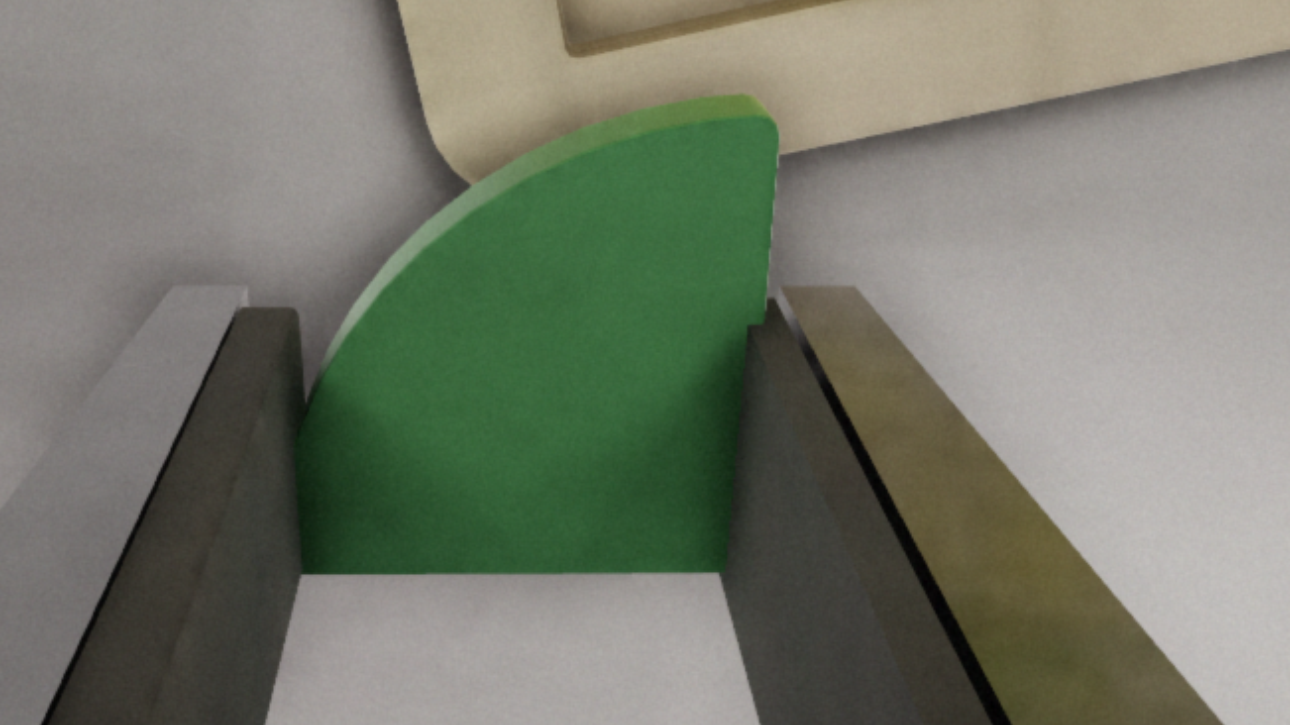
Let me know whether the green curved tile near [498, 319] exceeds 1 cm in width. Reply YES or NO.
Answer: YES
